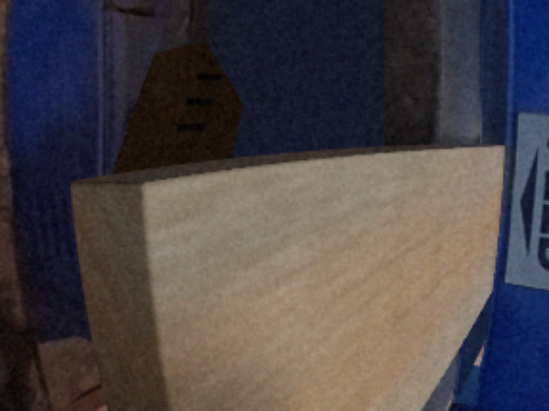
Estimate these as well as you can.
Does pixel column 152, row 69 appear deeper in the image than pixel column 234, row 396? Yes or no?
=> Yes.
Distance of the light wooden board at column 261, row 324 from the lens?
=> The light wooden board at column 261, row 324 sits about 109 millimetres away.
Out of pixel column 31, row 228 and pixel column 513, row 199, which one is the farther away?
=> Pixel column 31, row 228, I'd say.
